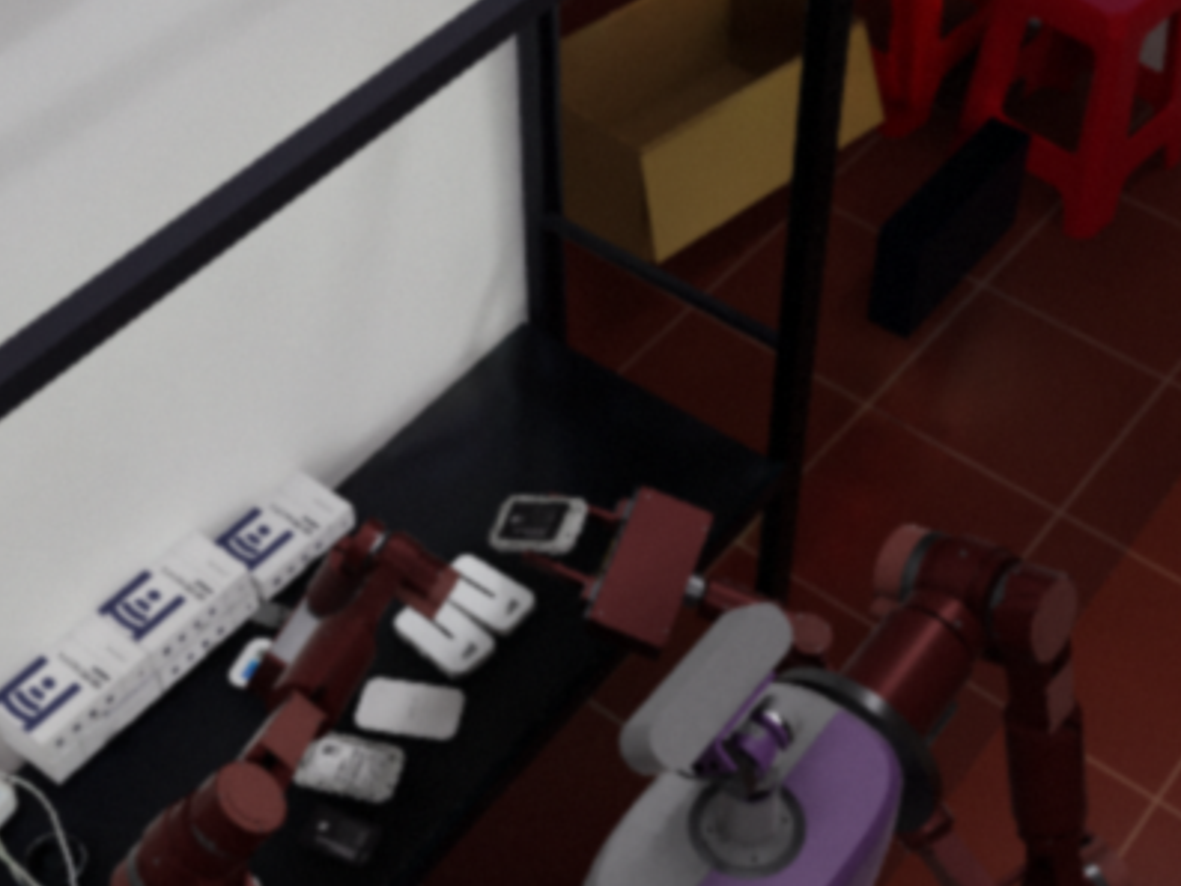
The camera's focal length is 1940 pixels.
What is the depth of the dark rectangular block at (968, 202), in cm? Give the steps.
Real span ≈ 46.4 cm
Endpoints: (868, 311), (1031, 135)
Apparent span = √((1031 − 868)² + (311 − 135)²) = 240 px
Depth = focal length × real span ÷ apparent span = 1940 × 46.4 ÷ 240 = 375.1 cm
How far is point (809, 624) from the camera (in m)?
2.036
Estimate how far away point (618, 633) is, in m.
1.987
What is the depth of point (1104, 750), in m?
3.026
